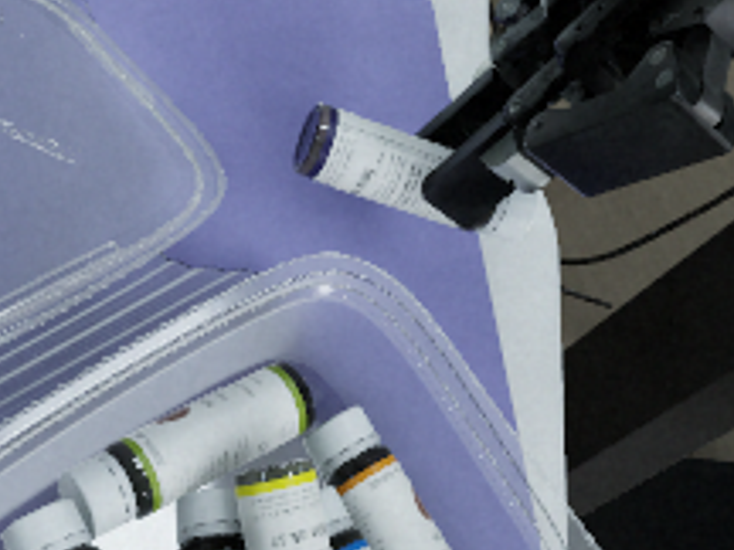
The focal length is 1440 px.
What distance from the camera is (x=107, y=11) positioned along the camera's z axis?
1.680 feet

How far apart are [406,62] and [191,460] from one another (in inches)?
7.74

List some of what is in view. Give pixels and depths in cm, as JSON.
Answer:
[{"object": "white bottle", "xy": [375, 161], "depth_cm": 44.5}]

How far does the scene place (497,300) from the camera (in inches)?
20.77

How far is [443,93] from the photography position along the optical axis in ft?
1.82

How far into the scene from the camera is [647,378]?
0.82m

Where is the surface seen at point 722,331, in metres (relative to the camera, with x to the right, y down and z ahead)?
(0.187, 0.029, 0.757)

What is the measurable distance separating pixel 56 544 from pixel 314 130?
14.2 centimetres

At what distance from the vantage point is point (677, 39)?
39.0 cm

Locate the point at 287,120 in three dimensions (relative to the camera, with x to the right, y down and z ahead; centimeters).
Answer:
(-2.9, -5.6, 52.3)

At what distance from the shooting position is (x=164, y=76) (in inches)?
20.09

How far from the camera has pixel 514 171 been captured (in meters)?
0.43

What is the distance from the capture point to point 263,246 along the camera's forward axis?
49.7 cm
